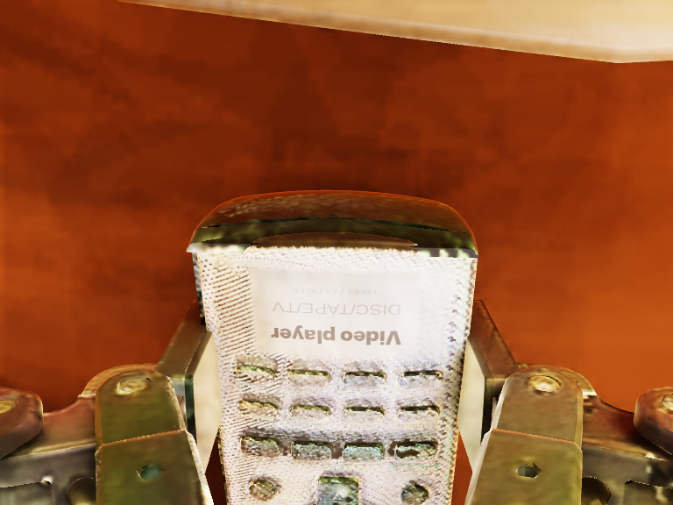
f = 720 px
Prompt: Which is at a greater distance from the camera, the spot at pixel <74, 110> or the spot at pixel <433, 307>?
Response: The spot at pixel <74, 110>.

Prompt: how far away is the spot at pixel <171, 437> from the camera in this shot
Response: 0.088 metres.

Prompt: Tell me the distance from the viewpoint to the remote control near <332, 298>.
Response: 0.127 metres.

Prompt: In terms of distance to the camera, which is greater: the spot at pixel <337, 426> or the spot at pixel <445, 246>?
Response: The spot at pixel <337, 426>.

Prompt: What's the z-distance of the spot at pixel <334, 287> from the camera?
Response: 0.126 metres.

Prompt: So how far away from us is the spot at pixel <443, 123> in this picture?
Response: 0.161 metres.

